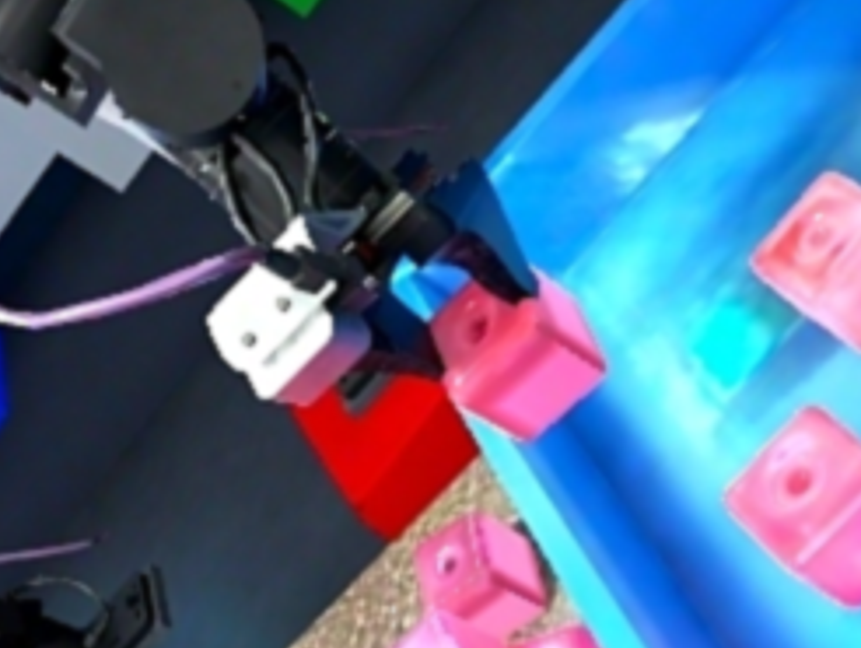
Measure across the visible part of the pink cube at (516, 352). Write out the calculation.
Physical span ~ 7.5 cm
Endpoints: (459, 287), (565, 409)
Apparent span = sqrt((565 - 459)**2 + (409 - 287)**2) = 162 px
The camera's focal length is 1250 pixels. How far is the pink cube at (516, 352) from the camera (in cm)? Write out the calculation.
Depth = focal length * physical span / apparent span = 1250 * 7.5 / 162 = 57.9 cm
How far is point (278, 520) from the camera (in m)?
2.39
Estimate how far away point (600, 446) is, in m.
0.70
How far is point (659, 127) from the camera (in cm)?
76.7
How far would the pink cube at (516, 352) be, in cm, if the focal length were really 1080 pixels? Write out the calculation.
Depth = focal length * physical span / apparent span = 1080 * 7.5 / 162 = 50.0 cm
